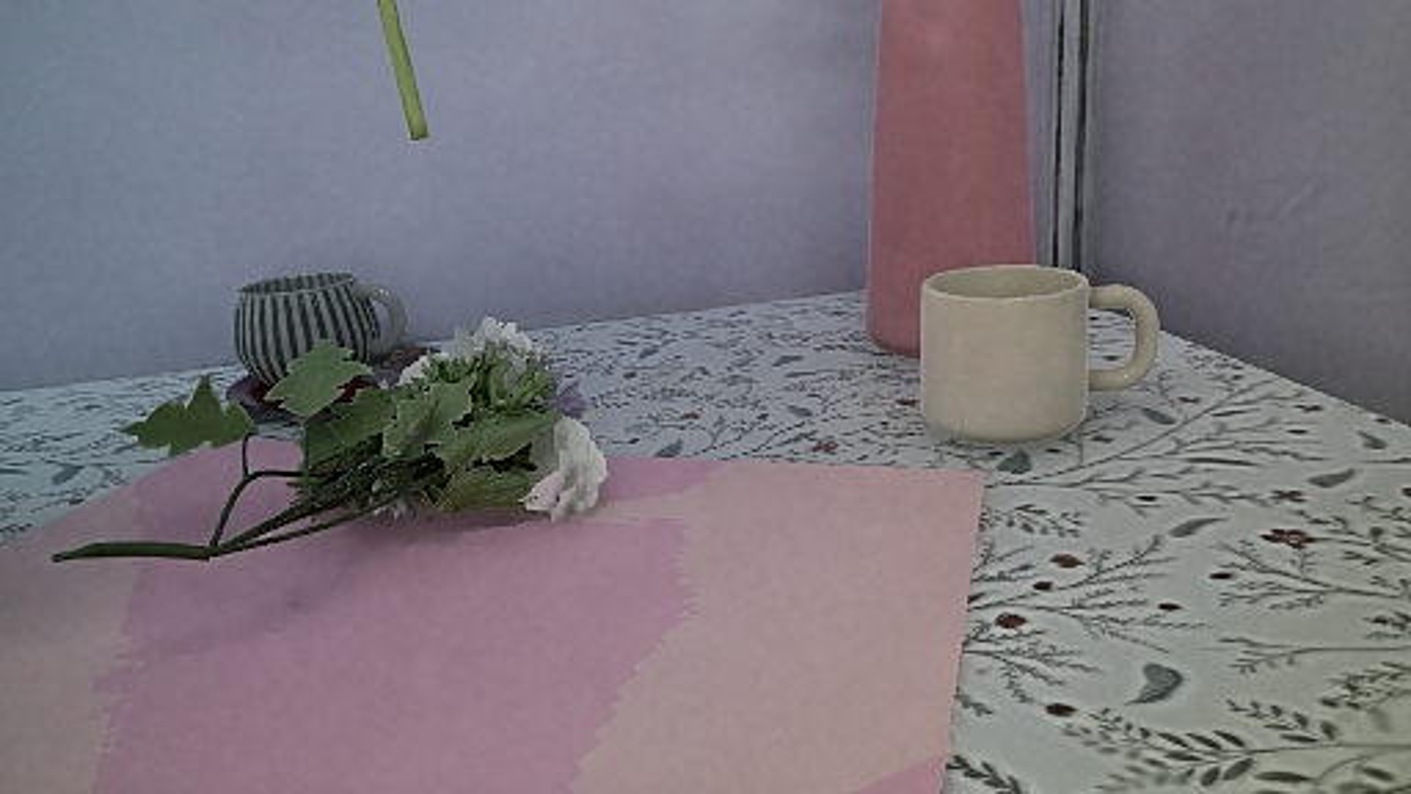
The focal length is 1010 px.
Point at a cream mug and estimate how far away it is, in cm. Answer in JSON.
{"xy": [1004, 381], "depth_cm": 54.6}
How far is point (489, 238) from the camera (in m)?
0.897
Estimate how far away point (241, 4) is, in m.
0.810
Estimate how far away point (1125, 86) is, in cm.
87.9
